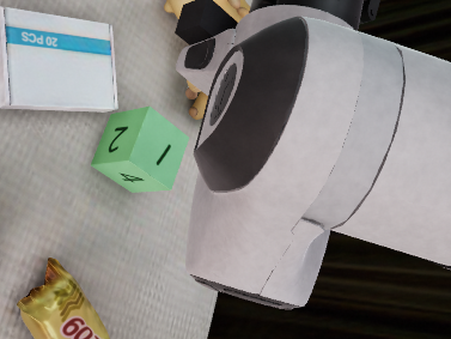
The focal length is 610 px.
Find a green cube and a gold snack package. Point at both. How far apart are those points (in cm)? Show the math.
Green cube: pixel (142, 144), depth ~ 62.9 cm
Gold snack package: pixel (50, 302), depth ~ 58.0 cm
Difference in the image plane ~ 17.3 cm
Depth difference = 62.9 - 58.0 = 4.9 cm
Total distance = sqrt(difference in the image plane**2 + depth difference**2) = sqrt(17.3**2 + 4.9**2) = 18.0 cm
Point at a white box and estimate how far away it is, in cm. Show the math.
Location: (75, 77)
Edges: (50, 109), (54, 15)
Size in pixels = sqrt((54 - 50)**2 + (109 - 15)**2) = 94 px
True size ~ 9.4 cm
Depth = focal length * true size / size in pixels = 610 * 9.4 / 94 = 61.0 cm
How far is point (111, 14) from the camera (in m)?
0.70
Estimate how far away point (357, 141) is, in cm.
25.6
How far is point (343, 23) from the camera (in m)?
0.38
